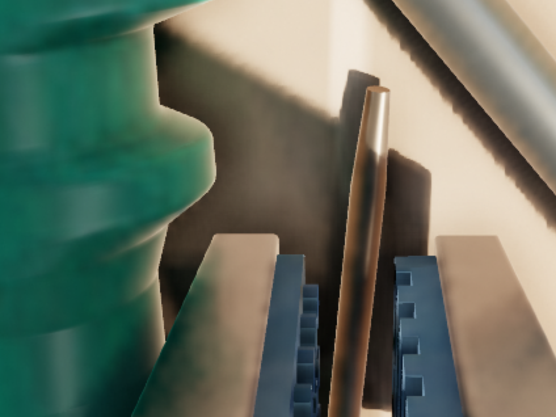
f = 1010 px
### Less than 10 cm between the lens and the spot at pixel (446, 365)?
yes

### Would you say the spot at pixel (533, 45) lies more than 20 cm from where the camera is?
no

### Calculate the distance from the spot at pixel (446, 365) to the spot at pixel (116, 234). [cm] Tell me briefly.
Just about 2.3 cm.

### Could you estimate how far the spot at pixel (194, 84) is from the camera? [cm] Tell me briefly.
Roughly 8.1 cm.

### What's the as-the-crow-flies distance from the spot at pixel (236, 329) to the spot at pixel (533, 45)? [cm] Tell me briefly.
2.6 cm or so.

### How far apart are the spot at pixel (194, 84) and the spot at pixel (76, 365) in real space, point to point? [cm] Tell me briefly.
Roughly 2.4 cm.

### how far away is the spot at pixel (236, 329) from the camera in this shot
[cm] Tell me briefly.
About 6.2 cm from the camera.

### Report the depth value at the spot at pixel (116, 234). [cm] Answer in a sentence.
The camera is 6.5 cm from the spot at pixel (116, 234).

